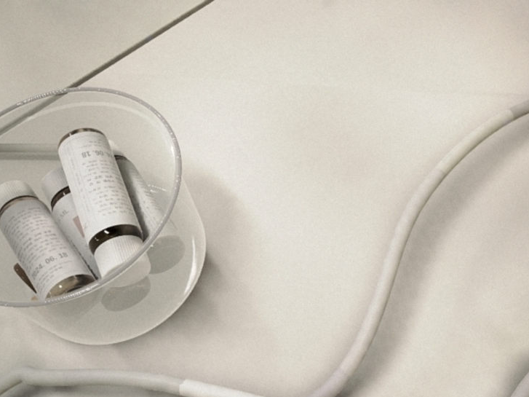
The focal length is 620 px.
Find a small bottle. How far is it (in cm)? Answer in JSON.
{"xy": [84, 154], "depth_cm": 28.7}
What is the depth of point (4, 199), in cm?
30.1
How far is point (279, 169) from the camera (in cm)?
36.0
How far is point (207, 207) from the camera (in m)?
0.352
